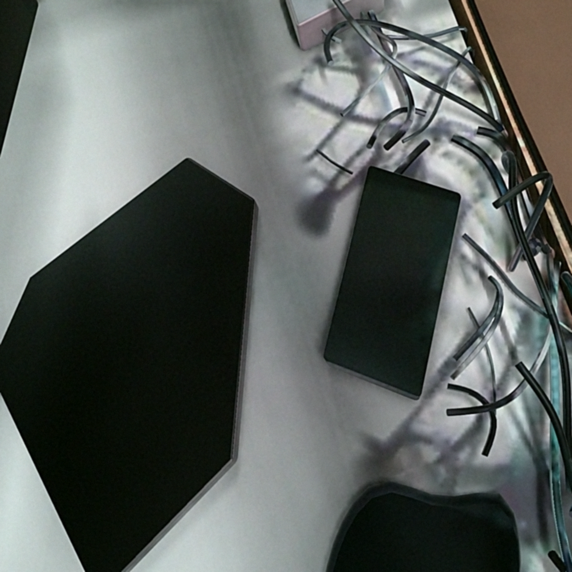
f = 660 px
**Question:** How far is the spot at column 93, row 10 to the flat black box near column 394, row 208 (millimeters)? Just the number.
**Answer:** 342

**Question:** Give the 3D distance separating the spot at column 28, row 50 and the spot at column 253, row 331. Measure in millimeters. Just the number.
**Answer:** 340

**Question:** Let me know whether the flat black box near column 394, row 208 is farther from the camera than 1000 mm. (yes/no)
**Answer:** no

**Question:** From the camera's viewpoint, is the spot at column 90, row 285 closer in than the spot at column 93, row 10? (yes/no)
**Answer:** yes

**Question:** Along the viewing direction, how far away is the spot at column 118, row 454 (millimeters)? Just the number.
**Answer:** 472

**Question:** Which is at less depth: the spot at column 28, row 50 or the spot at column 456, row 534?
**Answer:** spot at column 456, row 534

